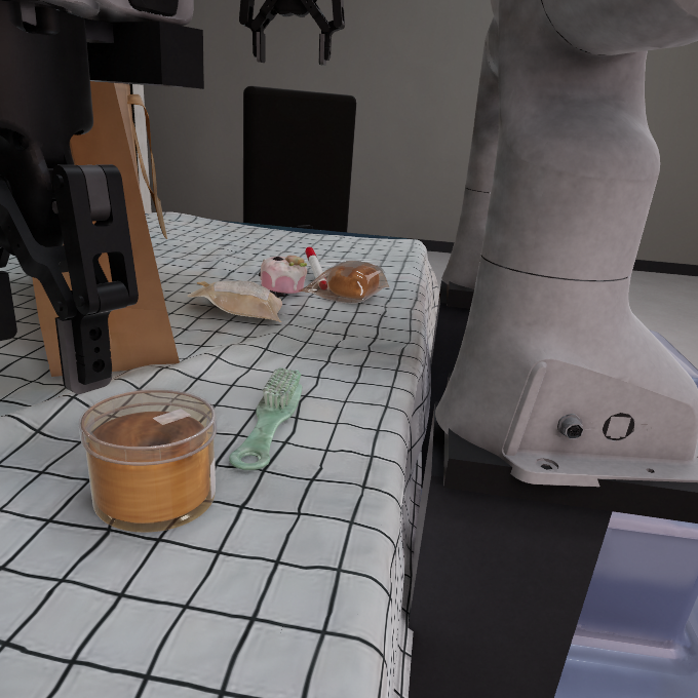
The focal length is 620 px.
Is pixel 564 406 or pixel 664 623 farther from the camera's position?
pixel 664 623

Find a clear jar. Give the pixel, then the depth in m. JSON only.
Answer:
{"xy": [170, 507], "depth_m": 0.380}

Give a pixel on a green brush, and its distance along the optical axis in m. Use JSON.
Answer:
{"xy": [278, 385], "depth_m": 0.562}

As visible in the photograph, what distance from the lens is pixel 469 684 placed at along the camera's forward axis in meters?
0.546

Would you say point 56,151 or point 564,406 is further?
point 564,406

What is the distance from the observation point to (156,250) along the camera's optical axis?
44.33 inches

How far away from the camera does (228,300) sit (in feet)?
2.594

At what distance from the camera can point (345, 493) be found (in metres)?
0.441

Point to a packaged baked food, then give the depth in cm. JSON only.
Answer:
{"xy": [350, 279], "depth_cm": 87.9}

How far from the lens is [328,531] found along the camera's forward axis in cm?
39.4

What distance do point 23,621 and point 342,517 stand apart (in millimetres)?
196

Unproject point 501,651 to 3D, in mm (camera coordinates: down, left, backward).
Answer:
(270, -136, -527)

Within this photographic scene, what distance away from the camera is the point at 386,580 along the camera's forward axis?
1.207ft

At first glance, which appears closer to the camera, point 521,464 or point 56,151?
point 56,151

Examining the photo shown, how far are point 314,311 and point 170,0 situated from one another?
56.0 cm

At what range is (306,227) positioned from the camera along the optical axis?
2036 mm

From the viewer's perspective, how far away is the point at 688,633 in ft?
2.531

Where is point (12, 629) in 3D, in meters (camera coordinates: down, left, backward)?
(0.145, 0.173, -0.304)

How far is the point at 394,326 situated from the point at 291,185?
50.21 inches

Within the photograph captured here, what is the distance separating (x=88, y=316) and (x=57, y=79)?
3.84 inches

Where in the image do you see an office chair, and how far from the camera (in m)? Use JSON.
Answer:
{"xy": [287, 134], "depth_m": 1.914}
